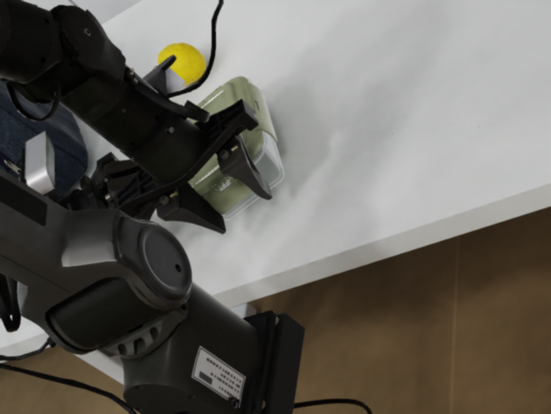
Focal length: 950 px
Prompt: From this vantage point, how far off is the black wire near <335, 400>? Tell me briefly.
Response: Roughly 0.996 meters.

Prompt: So how far away from us is pixel <70, 123> in this picture? Tell me briefly.
Response: The camera is 1.249 meters from pixel <70, 123>.

Prompt: Where along the depth axis is pixel <459, 106>, counting from the camera? Tell me briefly.
Response: That's 0.792 meters.

